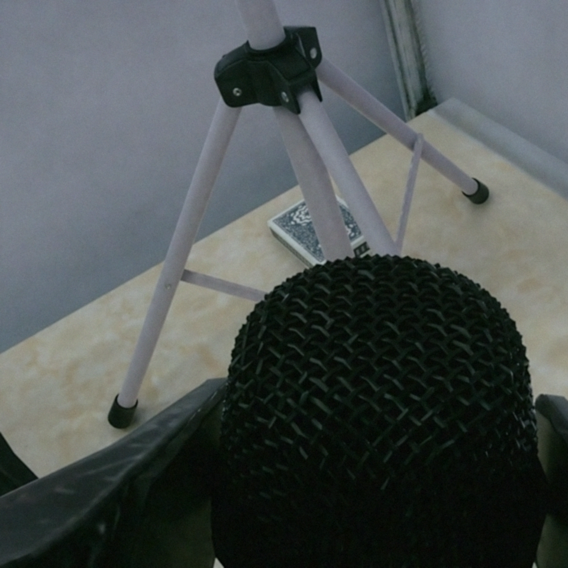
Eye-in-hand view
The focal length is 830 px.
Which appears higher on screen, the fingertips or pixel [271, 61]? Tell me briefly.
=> In the image, pixel [271, 61] appears higher than the fingertips.
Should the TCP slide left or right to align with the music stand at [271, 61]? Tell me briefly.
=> From what I can see, left.
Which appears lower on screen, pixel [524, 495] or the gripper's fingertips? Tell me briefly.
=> In the shot, pixel [524, 495] appears lower than the gripper's fingertips.
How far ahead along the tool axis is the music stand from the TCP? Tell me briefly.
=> Around 28.5 centimeters forward.
